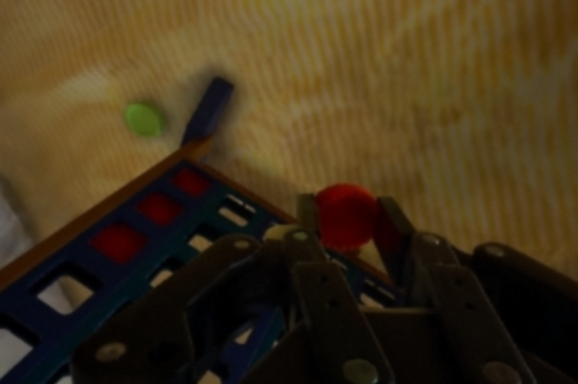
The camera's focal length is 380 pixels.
- What move do the gripper fingers need, in their own frame, to reach the green disc located at (155, 124)?
- 129 mm left, 14 mm up, 147 mm forward
